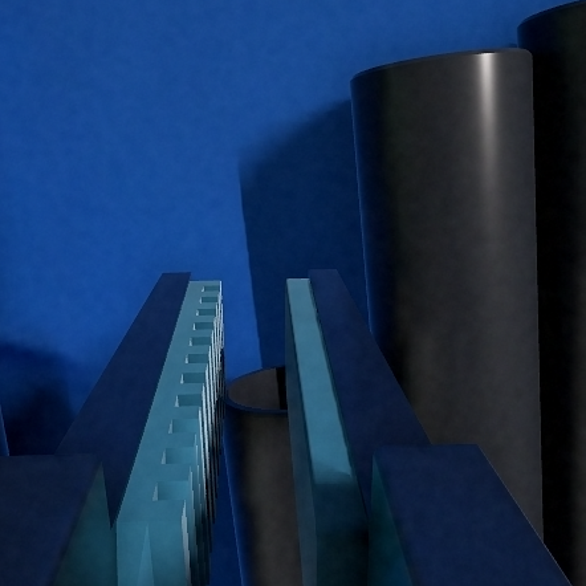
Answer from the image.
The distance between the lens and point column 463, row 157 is 87 mm.
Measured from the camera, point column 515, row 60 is 87 mm away.
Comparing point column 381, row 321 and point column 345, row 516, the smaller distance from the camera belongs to point column 345, row 516.
